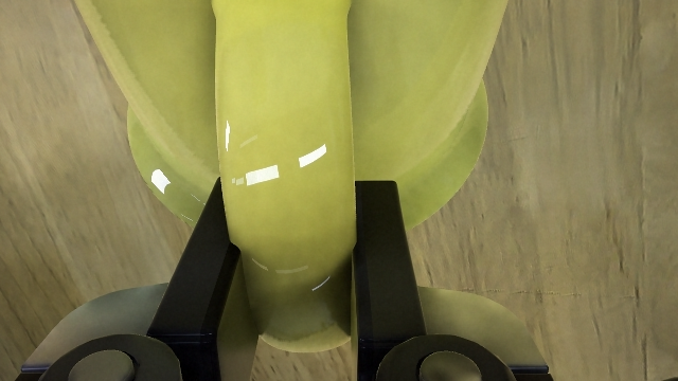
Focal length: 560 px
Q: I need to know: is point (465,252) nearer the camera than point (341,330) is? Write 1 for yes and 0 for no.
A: 0
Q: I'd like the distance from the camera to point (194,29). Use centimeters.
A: roughly 7.9 cm
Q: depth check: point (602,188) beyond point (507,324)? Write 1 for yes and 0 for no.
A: 1
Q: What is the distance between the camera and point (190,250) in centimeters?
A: roughly 6.7 cm
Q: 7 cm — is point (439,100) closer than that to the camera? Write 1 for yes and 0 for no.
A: 0
